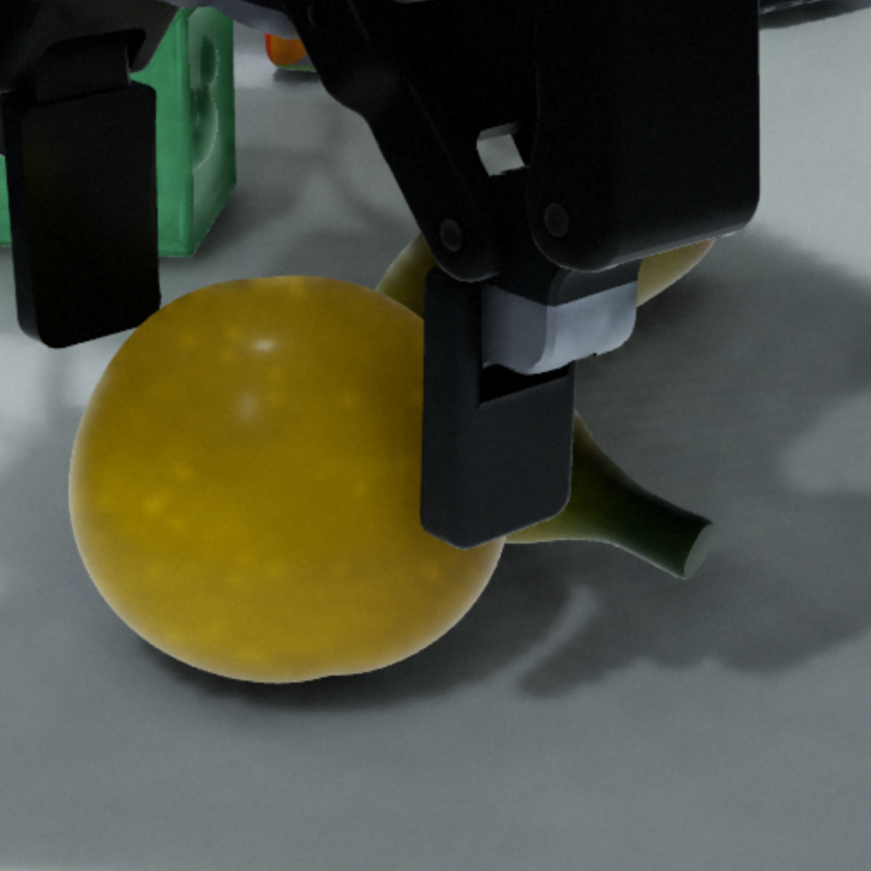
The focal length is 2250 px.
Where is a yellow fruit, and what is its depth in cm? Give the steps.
Location: (227, 439)
Edges: (195, 290), (341, 675)
Span in pixels = sqrt((341 - 195)^2 + (675 - 290)^2) = 412 px
Physical span: about 5.6 cm
Depth = focal length * physical span / span in pixels = 2250 * 5.6 / 412 = 30.6 cm
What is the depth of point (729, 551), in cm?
37.6
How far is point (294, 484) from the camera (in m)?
0.295
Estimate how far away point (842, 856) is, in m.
0.294
